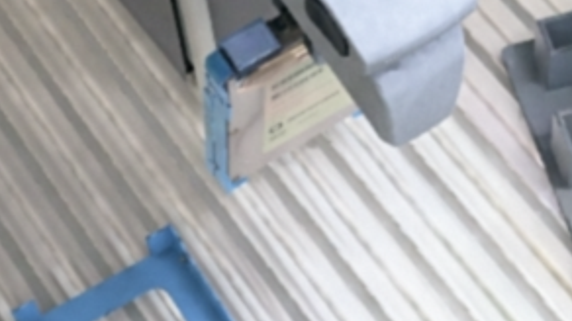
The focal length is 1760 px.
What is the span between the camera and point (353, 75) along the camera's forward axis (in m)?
0.834

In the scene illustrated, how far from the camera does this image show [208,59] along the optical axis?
906 mm

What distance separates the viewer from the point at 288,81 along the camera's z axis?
3.125ft

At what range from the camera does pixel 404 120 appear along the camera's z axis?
81.9 cm

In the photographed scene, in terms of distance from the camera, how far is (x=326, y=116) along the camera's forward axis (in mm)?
1033

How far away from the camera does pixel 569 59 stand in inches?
42.75

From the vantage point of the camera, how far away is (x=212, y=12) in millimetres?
1058

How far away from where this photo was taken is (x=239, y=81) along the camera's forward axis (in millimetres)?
912

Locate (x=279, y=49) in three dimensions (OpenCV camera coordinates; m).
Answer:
(-0.004, -0.057, 0.916)

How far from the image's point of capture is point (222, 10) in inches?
41.83
